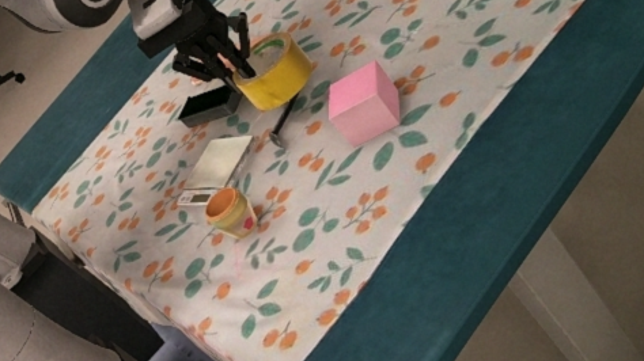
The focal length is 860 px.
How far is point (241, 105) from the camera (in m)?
1.393
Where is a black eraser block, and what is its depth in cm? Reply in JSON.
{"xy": [208, 102], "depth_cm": 141.0}
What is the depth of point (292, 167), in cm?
118.3
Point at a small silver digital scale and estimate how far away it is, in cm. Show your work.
Pixel: (215, 164)
Edges: (196, 207), (238, 137)
Size in pixels = sqrt((238 - 196)^2 + (207 - 137)^2) = 82 px
Real size ≈ 12.6 cm
Distance = focal length * real size / size in pixels = 860 * 12.6 / 82 = 132.1 cm
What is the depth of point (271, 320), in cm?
100.9
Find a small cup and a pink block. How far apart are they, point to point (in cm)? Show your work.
Small cup: at (238, 215), depth ≈ 111.9 cm
Pink block: at (367, 88), depth ≈ 107.5 cm
Offset across the image ≈ 22.6 cm
Depth offset = 111.9 - 107.5 = 4.4 cm
Distance = sqrt(offset across the image^2 + depth offset^2) = sqrt(22.6^2 + 4.4^2) = 23.0 cm
